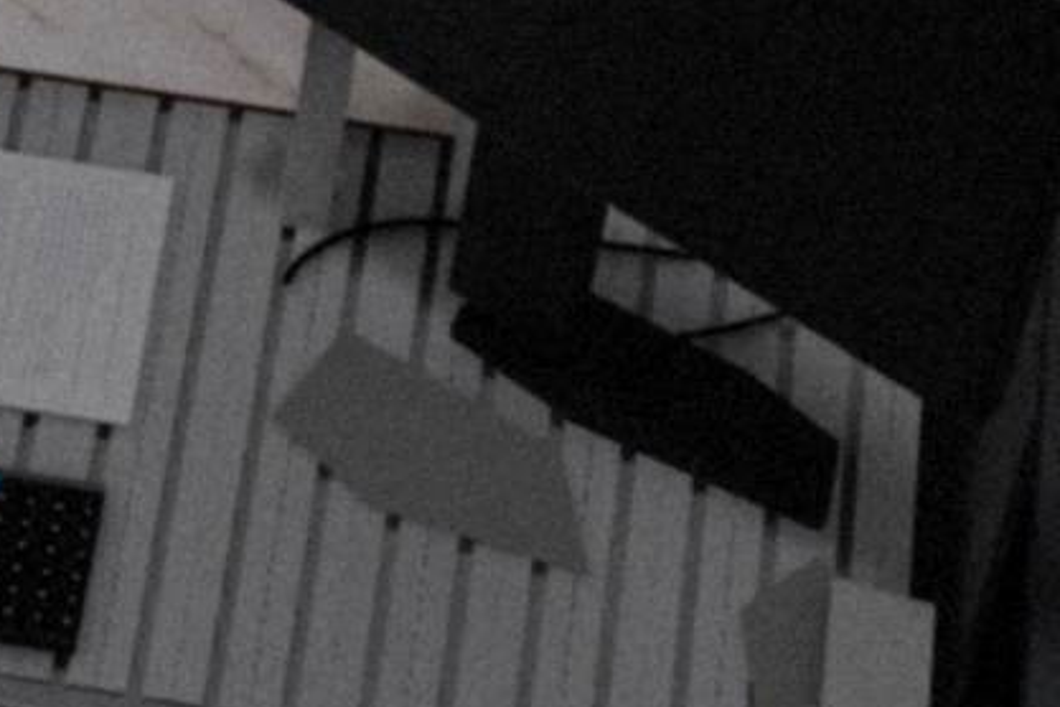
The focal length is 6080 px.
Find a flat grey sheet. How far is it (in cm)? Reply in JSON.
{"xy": [392, 443], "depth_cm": 363.6}
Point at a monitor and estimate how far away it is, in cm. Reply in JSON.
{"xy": [646, 31], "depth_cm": 338.9}
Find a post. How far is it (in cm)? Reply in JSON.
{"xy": [313, 158], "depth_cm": 370.3}
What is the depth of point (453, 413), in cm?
365.6
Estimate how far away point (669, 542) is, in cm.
360.6
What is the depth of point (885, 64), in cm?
327.9
